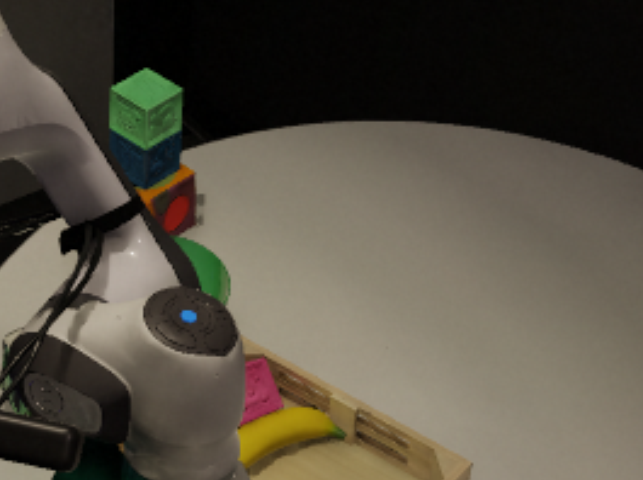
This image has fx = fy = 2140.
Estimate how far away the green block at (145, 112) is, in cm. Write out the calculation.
Physical size ≈ 9.1 cm
Endpoints: (145, 67), (145, 149)
Size in pixels = 149 − 67 = 82 px
Distance from the camera = focal length × physical size / size in pixels = 2140 × 9.1 / 82 = 237.5 cm
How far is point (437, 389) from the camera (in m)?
2.17
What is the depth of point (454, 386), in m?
2.17
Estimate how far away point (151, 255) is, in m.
1.65
